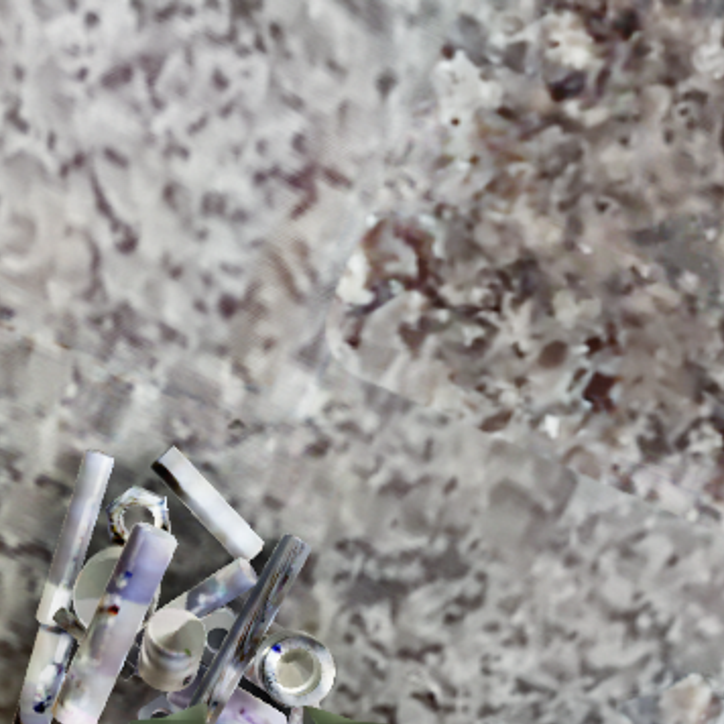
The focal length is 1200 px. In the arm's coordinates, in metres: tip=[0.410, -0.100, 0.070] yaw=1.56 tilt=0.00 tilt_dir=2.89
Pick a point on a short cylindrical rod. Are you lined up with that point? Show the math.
Short cylindrical rod: pixel (145, 560)
Where the gripper would land: (249, 659)
Error right in the image ≈ -0.022 m
Error up in the image ≈ 0.026 m
Image right, in the arm's axes = (cos(yaw), sin(yaw)) = (cos(1.56), sin(1.56)) = (0.011, 1.000)
Image up, in the arm's axes = (-sin(yaw), cos(yaw)) = (-1.000, 0.011)
Move = error right × image right + error up × image up = -0.022 × (0.011, 1.000) + 0.026 × (-1.000, 0.011) = (-0.026, -0.022) m
Target = tip + move = (0.410, -0.100) + (-0.026, -0.022) = (0.384, -0.122) m
Distance to move = √((-0.026)² + (-0.022)²) = 0.034 m
Lined up (within 0.02 m)? 0.034 ≥ 0.02, so no
